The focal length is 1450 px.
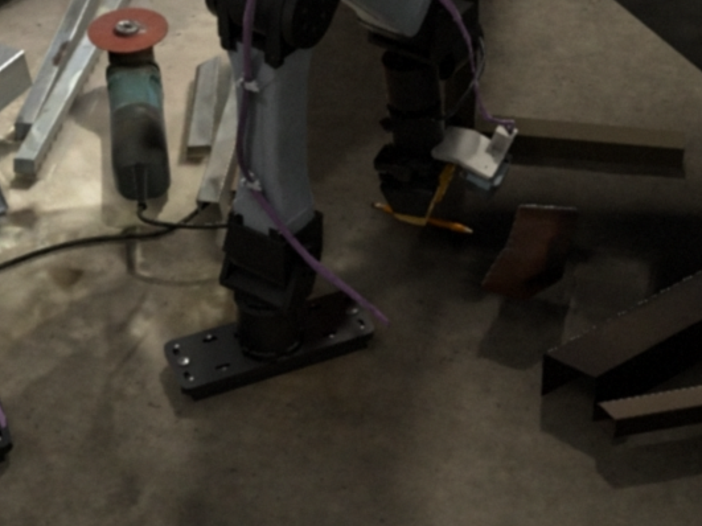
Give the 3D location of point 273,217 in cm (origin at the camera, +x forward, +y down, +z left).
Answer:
(131.6, -4.1, 7.0)

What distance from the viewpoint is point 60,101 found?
68.48 inches

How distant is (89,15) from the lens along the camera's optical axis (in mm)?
1917

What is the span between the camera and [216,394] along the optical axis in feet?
4.644

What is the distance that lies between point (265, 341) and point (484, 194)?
28.5 cm

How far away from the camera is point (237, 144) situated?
128.1 centimetres

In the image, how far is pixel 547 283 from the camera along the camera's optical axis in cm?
143.5

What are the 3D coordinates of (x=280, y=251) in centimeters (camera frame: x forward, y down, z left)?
(133.5, -1.0, 6.4)

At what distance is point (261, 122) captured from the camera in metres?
1.267

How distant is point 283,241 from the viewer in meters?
1.331

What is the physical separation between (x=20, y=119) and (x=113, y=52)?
136mm

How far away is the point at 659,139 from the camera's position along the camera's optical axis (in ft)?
5.418

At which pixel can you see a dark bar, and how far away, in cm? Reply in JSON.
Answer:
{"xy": [698, 316], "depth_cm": 138.9}
